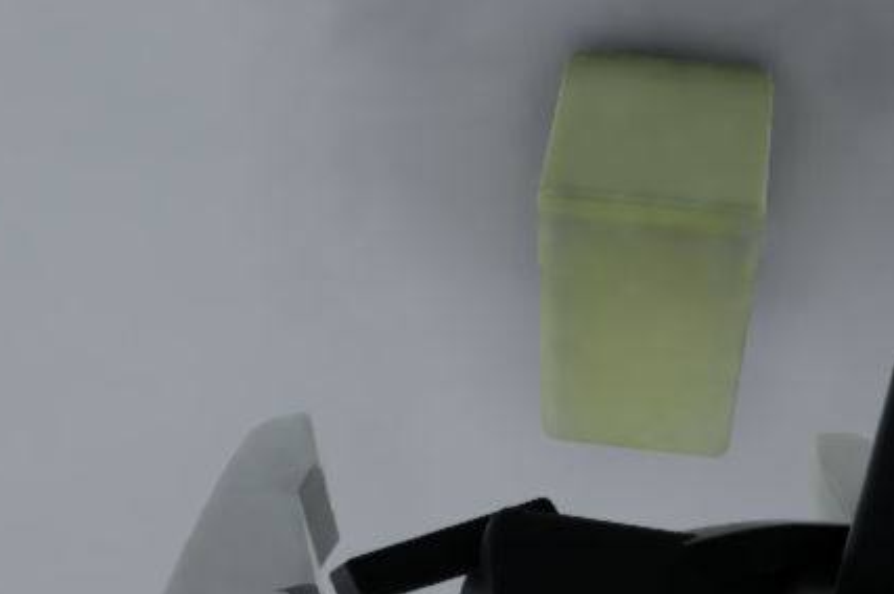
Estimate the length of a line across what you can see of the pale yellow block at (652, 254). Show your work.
Actual size ≈ 2.0 cm
Opposite edges: (538, 243), (757, 265)
Size in pixels = sqrt((757 - 538)^2 + (265 - 243)^2) = 220 px
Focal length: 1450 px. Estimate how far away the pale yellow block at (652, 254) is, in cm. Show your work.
Depth = focal length * actual size / size in pixels = 1450 * 2.0 / 220 = 13.2 cm
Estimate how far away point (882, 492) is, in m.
0.047
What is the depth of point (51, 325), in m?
0.187
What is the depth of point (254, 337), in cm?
18.3
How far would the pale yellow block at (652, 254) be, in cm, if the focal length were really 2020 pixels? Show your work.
Depth = focal length * actual size / size in pixels = 2020 * 2.0 / 220 = 18.4 cm
